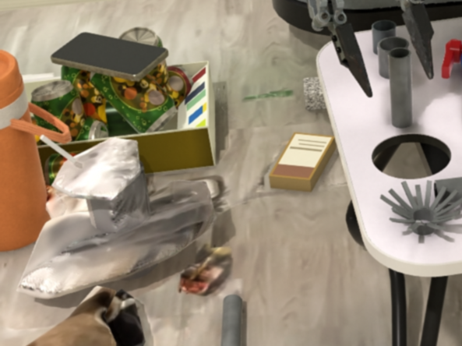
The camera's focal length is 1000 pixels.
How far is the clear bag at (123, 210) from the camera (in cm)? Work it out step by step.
Actual span ≈ 16.1 cm
Opposite edges: (112, 281), (134, 140)
Span in the image = √((134 − 112)² + (281 − 140)²) = 143 px
Depth = focal length × actual span / span in the image = 1000 × 16.1 / 143 = 112.6 cm
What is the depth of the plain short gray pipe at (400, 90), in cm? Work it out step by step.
Actual span ≈ 8.0 cm
Opposite edges: (399, 47), (402, 128)
Span in the image = √((402 − 399)² + (128 − 47)²) = 81 px
Depth = focal length × actual span / span in the image = 1000 × 8.0 / 81 = 98.8 cm
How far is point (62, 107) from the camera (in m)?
1.325
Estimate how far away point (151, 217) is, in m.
1.160
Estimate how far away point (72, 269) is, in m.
1.118
